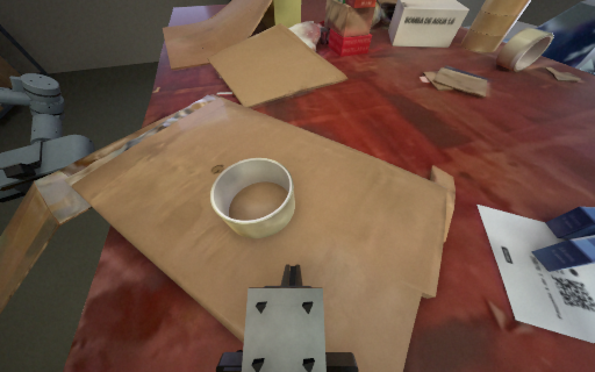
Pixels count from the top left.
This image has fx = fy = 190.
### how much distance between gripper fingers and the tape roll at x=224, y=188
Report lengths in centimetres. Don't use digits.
thirteen centimetres

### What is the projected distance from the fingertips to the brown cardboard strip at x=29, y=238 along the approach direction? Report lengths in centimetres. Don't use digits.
nine centimetres

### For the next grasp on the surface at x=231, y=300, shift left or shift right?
left

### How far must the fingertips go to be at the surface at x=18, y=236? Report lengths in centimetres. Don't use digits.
forty-two centimetres

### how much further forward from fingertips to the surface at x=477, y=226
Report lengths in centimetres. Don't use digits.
nine centimetres

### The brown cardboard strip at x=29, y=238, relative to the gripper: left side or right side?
left

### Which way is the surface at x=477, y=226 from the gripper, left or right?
right

